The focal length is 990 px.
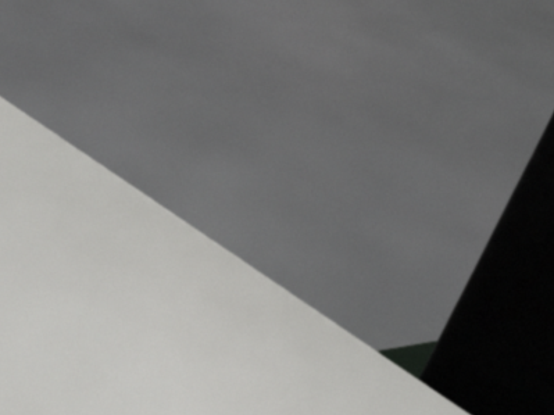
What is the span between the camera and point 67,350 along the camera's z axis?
0.37 metres

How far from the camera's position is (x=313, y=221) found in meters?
1.94

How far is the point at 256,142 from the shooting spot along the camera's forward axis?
212.3 centimetres

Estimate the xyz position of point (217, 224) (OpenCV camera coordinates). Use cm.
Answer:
(-11.1, 3.0, 184.0)

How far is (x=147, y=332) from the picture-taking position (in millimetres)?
391

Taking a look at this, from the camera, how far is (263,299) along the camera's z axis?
43.0 cm

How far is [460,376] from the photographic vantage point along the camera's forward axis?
895mm

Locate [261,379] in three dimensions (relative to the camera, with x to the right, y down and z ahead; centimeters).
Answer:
(-0.6, 6.6, 38.9)

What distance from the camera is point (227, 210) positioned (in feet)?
6.19

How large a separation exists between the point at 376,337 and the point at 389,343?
0.073 ft

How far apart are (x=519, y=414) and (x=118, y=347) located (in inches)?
22.58

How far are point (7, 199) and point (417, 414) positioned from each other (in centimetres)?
19.5

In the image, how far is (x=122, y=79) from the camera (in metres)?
2.18

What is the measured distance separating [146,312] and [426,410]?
4.61 inches

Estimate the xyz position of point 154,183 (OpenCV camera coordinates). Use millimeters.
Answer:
(-234, -45, 1886)

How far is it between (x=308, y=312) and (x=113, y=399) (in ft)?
0.35

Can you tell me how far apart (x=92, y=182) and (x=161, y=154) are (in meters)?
1.52

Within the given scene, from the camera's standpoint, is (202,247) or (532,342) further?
(532,342)

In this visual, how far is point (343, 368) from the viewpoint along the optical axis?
409 millimetres
